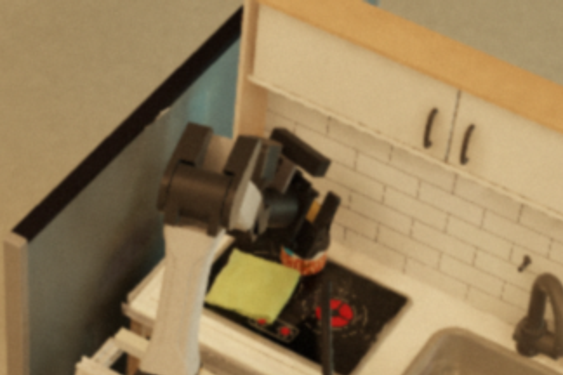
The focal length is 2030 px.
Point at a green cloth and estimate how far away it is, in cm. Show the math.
Pixel: (261, 294)
Opposite edges: (217, 274), (288, 298)
Size in the image = √((288 - 217)² + (298 - 274)²) = 75 px
True size ≈ 10.9 cm
Distance = focal length × true size / size in the image = 2030 × 10.9 / 75 = 295.0 cm
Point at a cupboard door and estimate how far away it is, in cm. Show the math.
Pixel: (343, 80)
Opposite edges: (256, 38), (453, 125)
Size in the image = √((453 - 256)² + (125 - 38)²) = 215 px
True size ≈ 29.3 cm
Distance = focal length × true size / size in the image = 2030 × 29.3 / 215 = 276.6 cm
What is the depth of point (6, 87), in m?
4.17
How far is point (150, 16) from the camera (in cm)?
434.6
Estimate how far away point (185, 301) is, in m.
2.42
